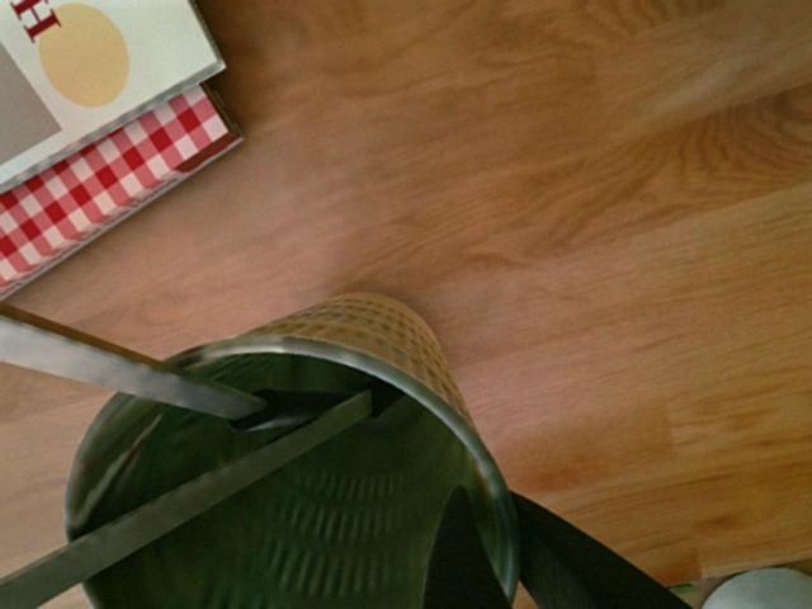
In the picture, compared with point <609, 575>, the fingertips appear higher.
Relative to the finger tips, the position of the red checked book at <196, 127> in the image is higher.
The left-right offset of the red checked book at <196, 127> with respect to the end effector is 13 centimeters to the left.
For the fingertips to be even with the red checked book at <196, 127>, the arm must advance 8 centimeters.
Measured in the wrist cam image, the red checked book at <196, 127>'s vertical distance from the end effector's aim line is 16 centimeters up.
